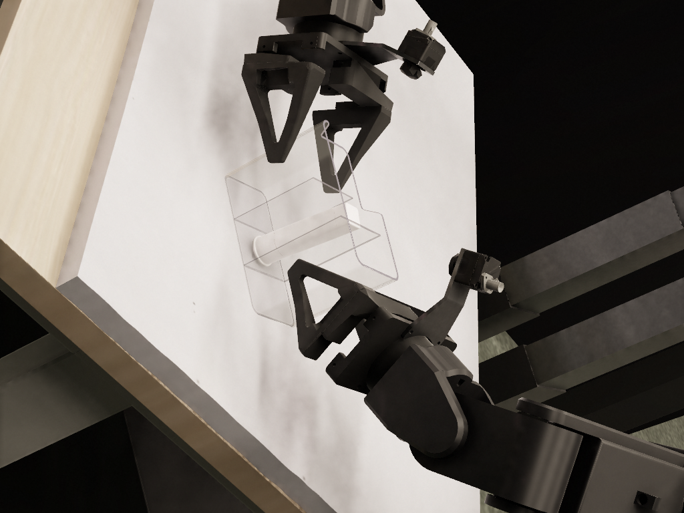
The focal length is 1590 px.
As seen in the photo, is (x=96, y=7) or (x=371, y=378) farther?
(x=96, y=7)

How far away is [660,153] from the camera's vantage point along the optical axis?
2.900 metres

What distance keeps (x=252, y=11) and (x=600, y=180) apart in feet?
5.304

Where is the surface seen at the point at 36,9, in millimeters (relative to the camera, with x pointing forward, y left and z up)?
(1179, 226, 183)

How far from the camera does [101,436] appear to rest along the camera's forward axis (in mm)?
1693

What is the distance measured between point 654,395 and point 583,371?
123.9cm

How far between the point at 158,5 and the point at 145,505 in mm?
584

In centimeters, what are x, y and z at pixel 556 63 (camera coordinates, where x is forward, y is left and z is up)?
(280.7, -37.9, 34.1)

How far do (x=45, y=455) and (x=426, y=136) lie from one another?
0.537 meters

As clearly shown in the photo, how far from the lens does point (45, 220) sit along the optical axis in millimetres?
1078

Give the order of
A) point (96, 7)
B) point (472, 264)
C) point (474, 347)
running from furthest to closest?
point (474, 347)
point (96, 7)
point (472, 264)

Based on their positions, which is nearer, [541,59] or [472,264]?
[472,264]

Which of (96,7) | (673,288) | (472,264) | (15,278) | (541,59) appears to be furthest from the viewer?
(541,59)

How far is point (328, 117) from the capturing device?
1.314 metres

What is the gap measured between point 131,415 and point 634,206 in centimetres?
58.2

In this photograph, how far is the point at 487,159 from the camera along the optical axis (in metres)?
2.965

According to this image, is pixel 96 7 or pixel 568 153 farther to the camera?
pixel 568 153

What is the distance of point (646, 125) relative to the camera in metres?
2.877

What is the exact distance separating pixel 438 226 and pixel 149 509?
420 mm

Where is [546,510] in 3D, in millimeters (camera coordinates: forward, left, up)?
(1072, -137, -171)

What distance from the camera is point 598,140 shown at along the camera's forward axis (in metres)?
2.914

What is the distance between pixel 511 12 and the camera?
9.007 ft

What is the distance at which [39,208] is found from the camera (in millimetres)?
1078
